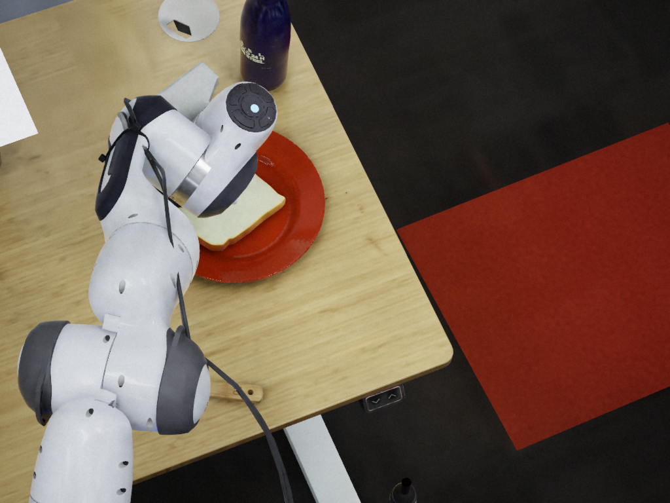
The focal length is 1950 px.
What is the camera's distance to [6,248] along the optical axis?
2.749m

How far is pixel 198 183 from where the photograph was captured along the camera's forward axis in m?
2.468

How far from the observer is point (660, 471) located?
11.582 feet

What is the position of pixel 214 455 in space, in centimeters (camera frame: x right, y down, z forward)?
(-21.5, 36.6, 350.7)

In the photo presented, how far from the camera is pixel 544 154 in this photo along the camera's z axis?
12.573ft

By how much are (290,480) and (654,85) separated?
1.119 meters

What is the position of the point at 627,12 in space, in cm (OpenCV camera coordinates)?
(60.0, -49.0, 400.1)

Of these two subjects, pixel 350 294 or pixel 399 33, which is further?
pixel 399 33

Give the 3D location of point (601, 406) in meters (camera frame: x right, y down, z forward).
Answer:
(0.489, 0.284, 3.584)

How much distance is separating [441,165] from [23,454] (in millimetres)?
1424

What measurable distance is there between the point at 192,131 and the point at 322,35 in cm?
149.6

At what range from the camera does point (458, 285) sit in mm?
3688

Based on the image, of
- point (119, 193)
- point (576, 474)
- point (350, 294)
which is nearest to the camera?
point (119, 193)

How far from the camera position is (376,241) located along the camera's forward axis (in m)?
2.785

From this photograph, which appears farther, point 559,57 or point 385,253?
point 559,57

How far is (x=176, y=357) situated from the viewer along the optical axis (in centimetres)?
216.9

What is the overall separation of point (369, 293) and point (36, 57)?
2.029 feet

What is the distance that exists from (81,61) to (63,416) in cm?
91.5

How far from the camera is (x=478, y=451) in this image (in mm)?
3533

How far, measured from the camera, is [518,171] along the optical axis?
12.507ft

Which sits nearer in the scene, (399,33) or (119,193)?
(119,193)

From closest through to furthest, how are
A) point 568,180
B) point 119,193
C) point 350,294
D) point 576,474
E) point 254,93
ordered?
point 119,193 → point 254,93 → point 350,294 → point 576,474 → point 568,180

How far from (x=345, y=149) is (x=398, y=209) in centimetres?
91.8
